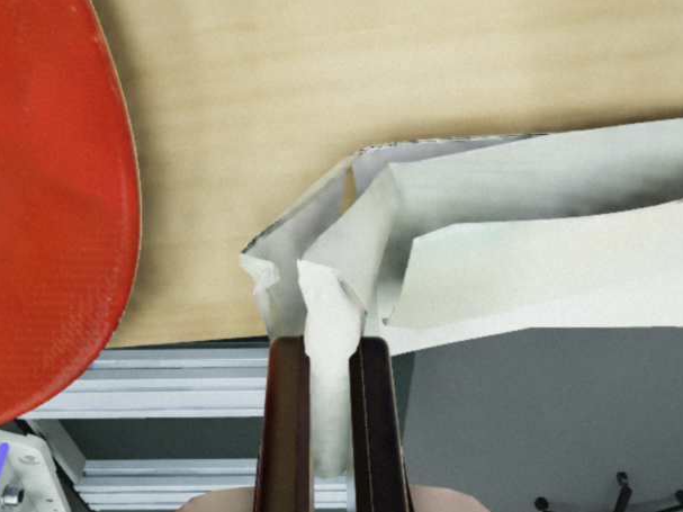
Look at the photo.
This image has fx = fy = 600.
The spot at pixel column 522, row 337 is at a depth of 1.821 m.
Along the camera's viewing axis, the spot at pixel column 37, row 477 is 0.484 m out.
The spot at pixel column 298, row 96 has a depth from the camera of 0.131 m.
